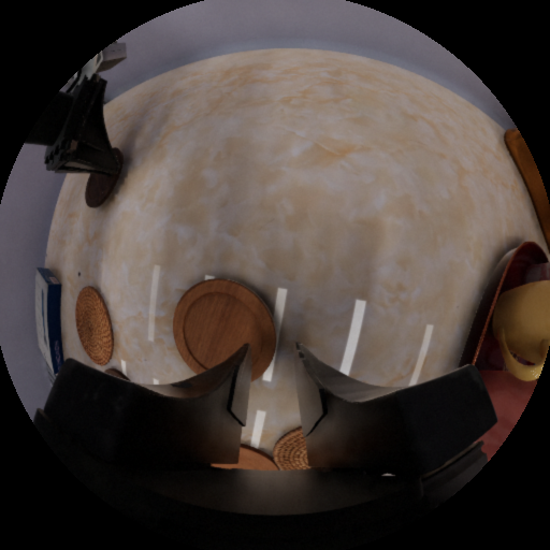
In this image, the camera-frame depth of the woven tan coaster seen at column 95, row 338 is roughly 17.1 cm.
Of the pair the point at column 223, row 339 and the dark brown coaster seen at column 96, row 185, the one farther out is the dark brown coaster seen at column 96, row 185.
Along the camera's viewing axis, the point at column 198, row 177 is 16.3 cm out.
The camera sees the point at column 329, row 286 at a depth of 14.4 cm.
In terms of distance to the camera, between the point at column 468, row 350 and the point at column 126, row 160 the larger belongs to the point at column 126, row 160.
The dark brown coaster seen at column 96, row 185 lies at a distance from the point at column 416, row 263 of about 39.0 cm.
